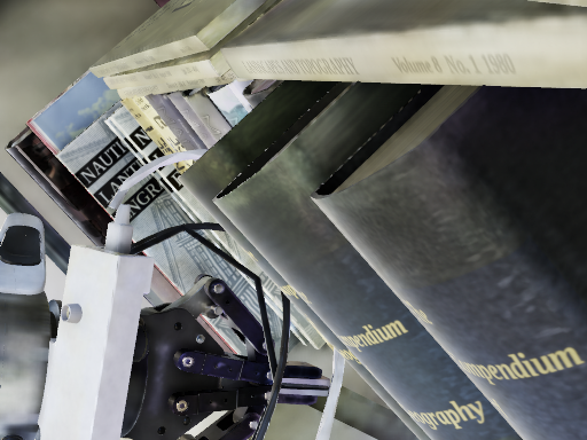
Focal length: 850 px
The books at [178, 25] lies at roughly 475mm from the camera.
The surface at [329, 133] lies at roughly 190mm from the camera.
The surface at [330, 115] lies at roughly 190mm from the camera.
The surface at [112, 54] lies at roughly 583mm from the camera.
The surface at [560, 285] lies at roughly 148mm from the camera.
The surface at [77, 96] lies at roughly 628mm from the camera.
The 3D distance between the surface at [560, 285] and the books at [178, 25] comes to 365mm.
